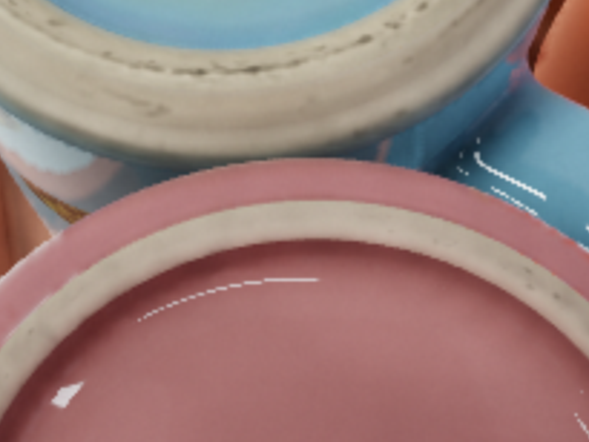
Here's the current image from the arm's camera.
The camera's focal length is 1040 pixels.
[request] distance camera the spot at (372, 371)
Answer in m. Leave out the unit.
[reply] 0.098
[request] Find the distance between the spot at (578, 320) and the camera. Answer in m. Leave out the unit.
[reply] 0.096
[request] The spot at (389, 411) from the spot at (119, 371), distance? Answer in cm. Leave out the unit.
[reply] 2.6
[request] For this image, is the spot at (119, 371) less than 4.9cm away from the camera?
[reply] No.
